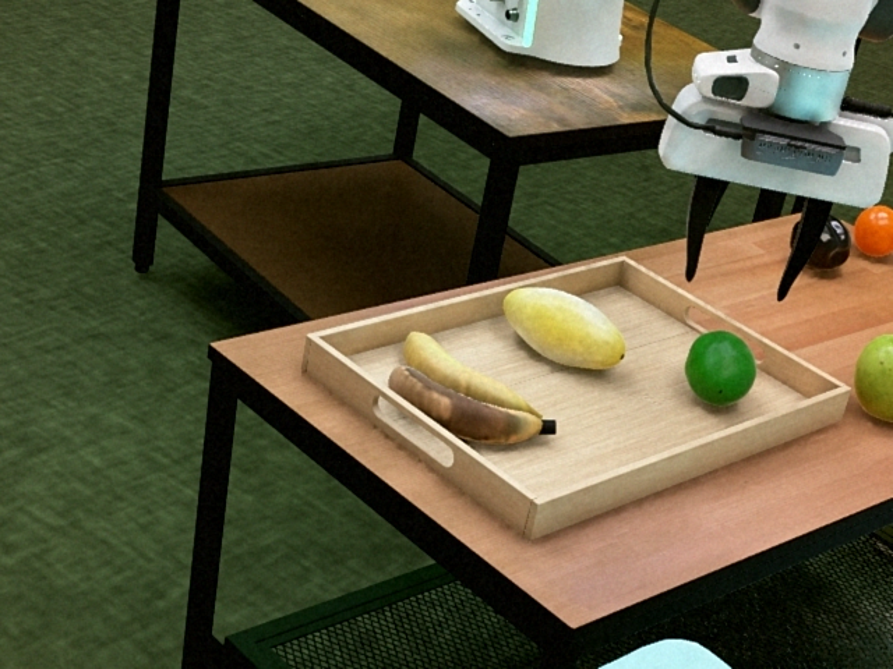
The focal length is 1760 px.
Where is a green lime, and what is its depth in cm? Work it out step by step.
Location: (712, 357)
Endpoints: (699, 336), (740, 399)
Apparent size = √((740 - 699)² + (399 - 336)²) = 75 px
Actual size ≈ 7.1 cm
Distance from the camera = focal length · actual size / apparent size = 1760 · 7.1 / 75 = 166.6 cm
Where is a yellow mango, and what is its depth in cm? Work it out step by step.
Location: (547, 322)
Endpoints: (505, 298), (623, 358)
Apparent size = √((623 - 505)² + (358 - 298)²) = 132 px
Actual size ≈ 12.8 cm
Distance from the camera = focal length · actual size / apparent size = 1760 · 12.8 / 132 = 170.7 cm
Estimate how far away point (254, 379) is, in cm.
154.9
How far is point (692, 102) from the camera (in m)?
1.530
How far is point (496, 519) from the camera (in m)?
1.420
